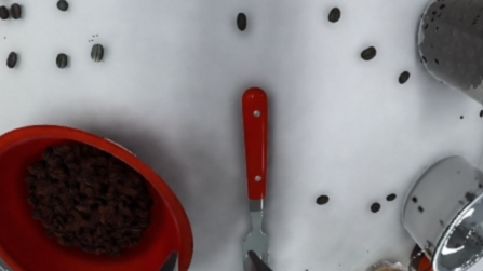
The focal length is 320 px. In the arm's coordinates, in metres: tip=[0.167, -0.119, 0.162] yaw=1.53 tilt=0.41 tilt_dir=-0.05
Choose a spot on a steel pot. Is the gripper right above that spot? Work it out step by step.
Steel pot: at (420, 204)
Spot straight below the gripper: (208, 172)
Offset right in the picture ≈ 0.183 m
Offset up in the picture ≈ -0.026 m
Picture right, in the arm's axes = (cos(yaw), sin(yaw)) = (cos(1.53), sin(1.53)) = (0.041, 0.999)
Picture up, in the arm's axes = (-sin(yaw), cos(yaw)) = (-0.999, 0.041)
Move = offset right * picture right + offset up * picture up = 0.183 * (0.041, 0.999) + (-0.026) * (-0.999, 0.041) = (0.033, 0.182) m
Goal = tip + move = (0.167, -0.119) + (0.033, 0.182) = (0.200, 0.063) m
Distance to move = sqrt(0.033^2 + 0.182^2) = 0.185 m
Lined up (within 0.02 m)? 0.185 >= 0.02, so no
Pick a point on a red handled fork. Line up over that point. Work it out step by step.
Red handled fork: at (255, 176)
Spot straight below the gripper: (208, 172)
Offset right in the picture ≈ 0.034 m
Offset up in the picture ≈ 0.002 m
Picture right, in the arm's axes = (cos(yaw), sin(yaw)) = (cos(1.53), sin(1.53)) = (0.041, 0.999)
Picture up, in the arm's axes = (-sin(yaw), cos(yaw)) = (-0.999, 0.041)
Move = offset right * picture right + offset up * picture up = 0.034 * (0.041, 0.999) + 0.002 * (-0.999, 0.041) = (-0.001, 0.034) m
Goal = tip + move = (0.167, -0.119) + (-0.001, 0.034) = (0.166, -0.085) m
Distance to move = sqrt((-0.001)^2 + 0.034^2) = 0.034 m
Already lined up (within 0.02 m)? 0.034 >= 0.02, so no
